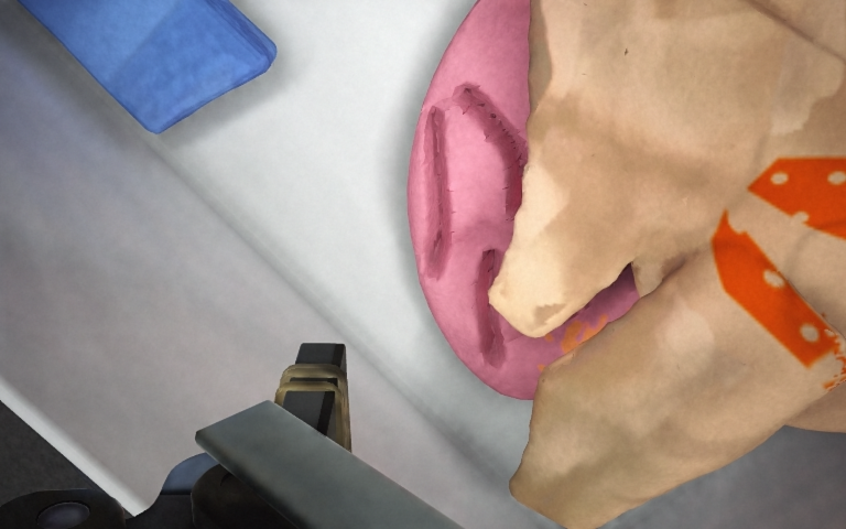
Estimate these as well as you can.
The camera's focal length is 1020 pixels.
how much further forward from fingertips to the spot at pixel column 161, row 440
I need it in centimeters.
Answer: approx. 9.4 centimeters
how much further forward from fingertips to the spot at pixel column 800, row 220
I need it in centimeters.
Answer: approx. 13.4 centimeters
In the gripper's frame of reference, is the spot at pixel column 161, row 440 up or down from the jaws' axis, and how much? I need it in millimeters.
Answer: 67 millimeters down
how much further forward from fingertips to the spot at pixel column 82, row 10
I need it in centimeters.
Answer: approx. 20.1 centimeters
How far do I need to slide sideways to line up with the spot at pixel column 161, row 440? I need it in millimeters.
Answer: 105 millimeters left
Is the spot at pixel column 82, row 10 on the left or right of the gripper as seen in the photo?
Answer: left
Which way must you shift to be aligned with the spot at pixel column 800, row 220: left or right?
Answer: right
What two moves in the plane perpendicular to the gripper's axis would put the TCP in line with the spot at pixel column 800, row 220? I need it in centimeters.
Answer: 7.7 centimeters right, 1.5 centimeters down
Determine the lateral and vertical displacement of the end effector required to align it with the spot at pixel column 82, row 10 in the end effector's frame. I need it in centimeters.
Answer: 15.1 centimeters left, 3.8 centimeters up
